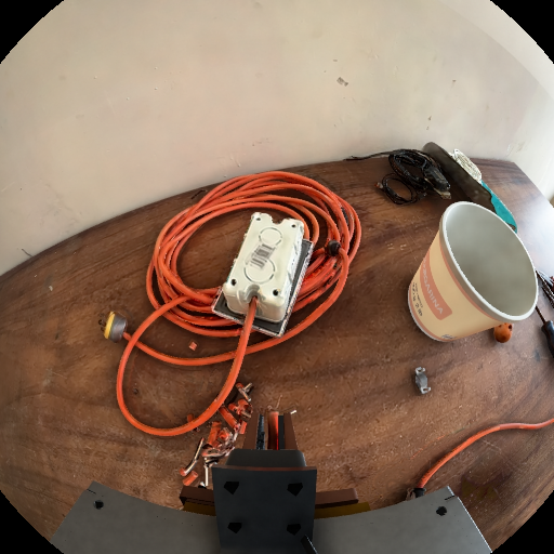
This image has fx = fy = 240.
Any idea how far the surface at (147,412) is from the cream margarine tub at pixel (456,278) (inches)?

13.2 in

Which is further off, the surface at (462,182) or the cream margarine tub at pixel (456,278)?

the surface at (462,182)

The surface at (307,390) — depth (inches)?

8.9 in

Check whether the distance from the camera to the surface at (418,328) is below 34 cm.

yep

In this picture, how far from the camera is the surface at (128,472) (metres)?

0.174 m

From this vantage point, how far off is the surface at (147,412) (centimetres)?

21.4 cm

